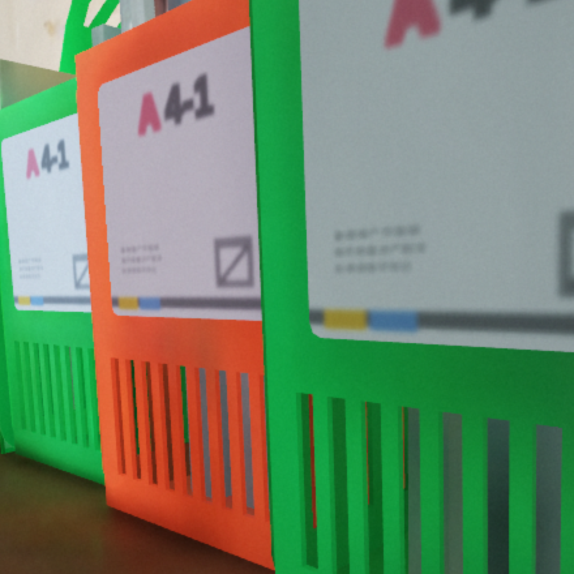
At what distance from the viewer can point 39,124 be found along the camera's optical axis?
10.50 inches

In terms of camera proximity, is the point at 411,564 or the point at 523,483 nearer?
the point at 523,483

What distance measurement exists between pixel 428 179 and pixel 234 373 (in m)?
0.082

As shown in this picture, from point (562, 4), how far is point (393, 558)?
0.098 meters

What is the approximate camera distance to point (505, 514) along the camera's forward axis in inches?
4.65

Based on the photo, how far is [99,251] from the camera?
0.219m

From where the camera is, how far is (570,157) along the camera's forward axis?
3.82 inches

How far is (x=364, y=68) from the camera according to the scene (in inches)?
4.87

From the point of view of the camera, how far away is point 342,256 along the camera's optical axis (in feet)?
0.423

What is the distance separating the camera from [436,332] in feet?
0.374

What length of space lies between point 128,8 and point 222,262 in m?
0.178

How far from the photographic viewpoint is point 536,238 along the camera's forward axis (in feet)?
0.331

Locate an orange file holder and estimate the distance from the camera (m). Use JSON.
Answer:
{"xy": [201, 219], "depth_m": 0.181}

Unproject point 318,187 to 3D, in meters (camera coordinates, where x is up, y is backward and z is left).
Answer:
(0.019, -0.133, -0.006)

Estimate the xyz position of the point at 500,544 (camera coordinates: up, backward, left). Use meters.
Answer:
(-0.048, -0.119, -0.040)

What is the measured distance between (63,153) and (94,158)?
43 millimetres

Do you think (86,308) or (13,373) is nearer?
(86,308)

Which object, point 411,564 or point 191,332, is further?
point 191,332
